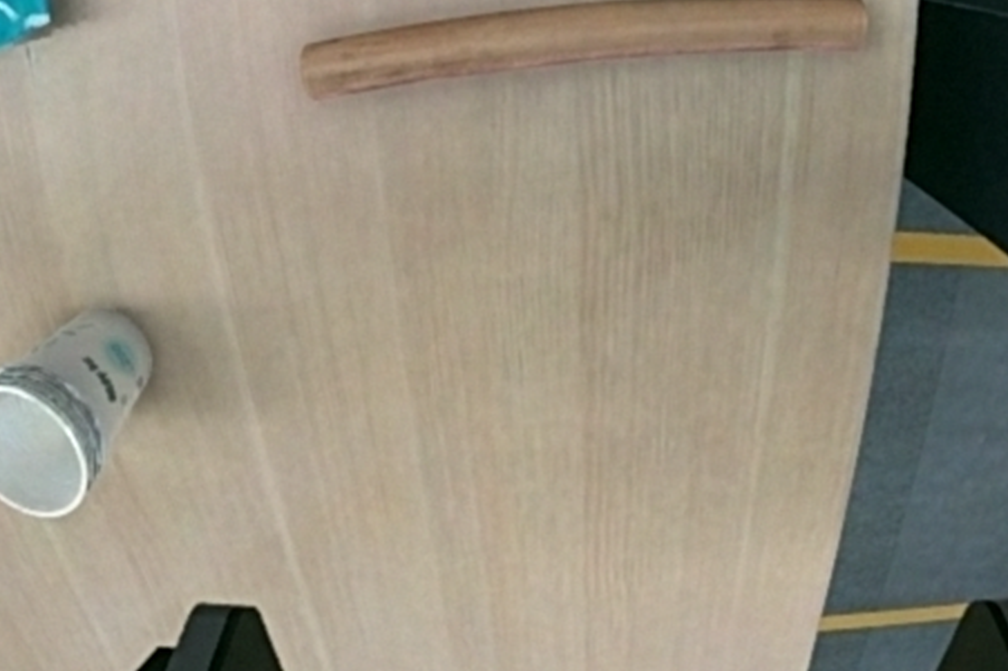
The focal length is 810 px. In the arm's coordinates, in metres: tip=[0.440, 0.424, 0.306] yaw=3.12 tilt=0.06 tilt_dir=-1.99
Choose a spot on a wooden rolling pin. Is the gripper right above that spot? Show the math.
Wooden rolling pin: pixel (611, 32)
Where the gripper would land: (569, 124)
Offset right in the picture ≈ 0.016 m
Offset up in the picture ≈ 0.045 m
Picture right, in the arm's axes = (cos(yaw), sin(yaw)) = (cos(3.12), sin(3.12)) = (-1.000, 0.022)
Picture up, in the arm's axes = (-sin(yaw), cos(yaw)) = (-0.022, -1.000)
Move = offset right · picture right + offset up · picture up = 0.016 · (-1.000, 0.022) + 0.045 · (-0.022, -1.000) = (-0.017, -0.045) m
New position = tip + move = (0.440, 0.424) + (-0.017, -0.045) = (0.423, 0.379) m
Distance to move = √((-0.017)² + (-0.045)²) = 0.048 m
Lined up (within 0.02 m)? 0.048 ≥ 0.02, so no
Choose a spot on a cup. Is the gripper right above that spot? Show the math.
Cup: pixel (121, 367)
Where the gripper would land: (569, 124)
Offset right in the picture ≈ -0.227 m
Offset up in the picture ≈ -0.099 m
Picture right, in the arm's axes = (cos(yaw), sin(yaw)) = (cos(3.12), sin(3.12)) = (-1.000, 0.022)
Picture up, in the arm's axes = (-sin(yaw), cos(yaw)) = (-0.022, -1.000)
Move = offset right · picture right + offset up · picture up = -0.227 · (-1.000, 0.022) + (-0.099) · (-0.022, -1.000) = (0.229, 0.094) m
New position = tip + move = (0.440, 0.424) + (0.229, 0.094) = (0.669, 0.518) m
Distance to move = √(0.229² + 0.094²) = 0.248 m
Lined up (within 0.02 m)? 0.248 ≥ 0.02, so no
